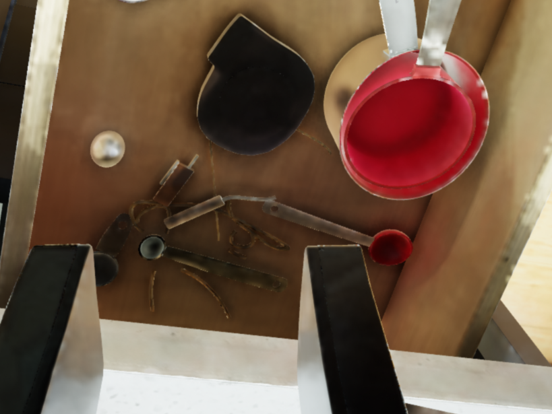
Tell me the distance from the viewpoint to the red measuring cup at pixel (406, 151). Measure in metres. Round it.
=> About 0.48 m.
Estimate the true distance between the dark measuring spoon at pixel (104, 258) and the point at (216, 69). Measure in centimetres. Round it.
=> Looks like 14 cm.
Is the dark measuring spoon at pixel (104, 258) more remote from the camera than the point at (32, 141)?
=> Yes
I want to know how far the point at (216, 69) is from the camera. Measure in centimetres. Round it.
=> I'd say 43 cm.
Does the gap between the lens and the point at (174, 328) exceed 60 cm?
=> No
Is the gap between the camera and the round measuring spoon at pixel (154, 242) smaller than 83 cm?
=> Yes
